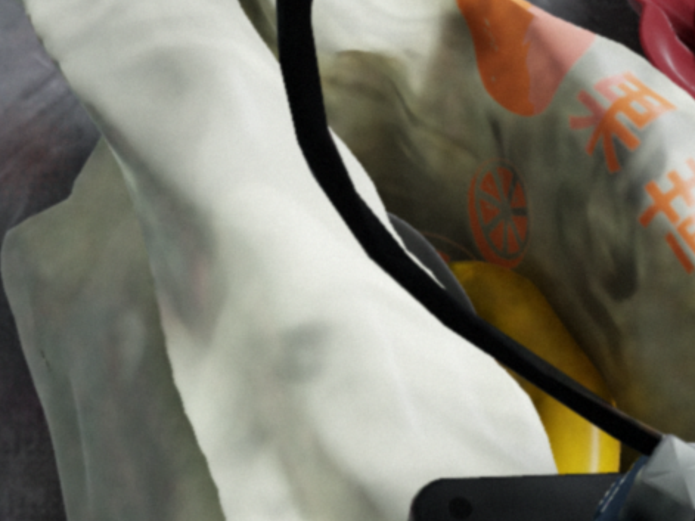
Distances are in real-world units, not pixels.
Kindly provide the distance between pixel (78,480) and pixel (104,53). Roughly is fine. approximately 0.11 m
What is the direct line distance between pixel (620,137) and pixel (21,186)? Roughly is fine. approximately 0.23 m
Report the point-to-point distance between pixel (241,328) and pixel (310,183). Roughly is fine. approximately 0.04 m
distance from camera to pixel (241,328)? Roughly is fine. approximately 0.22 m
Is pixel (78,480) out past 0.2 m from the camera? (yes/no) yes
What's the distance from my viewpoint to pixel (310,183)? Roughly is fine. approximately 0.25 m
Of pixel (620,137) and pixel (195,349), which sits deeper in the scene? pixel (620,137)
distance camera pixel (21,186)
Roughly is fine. approximately 0.41 m
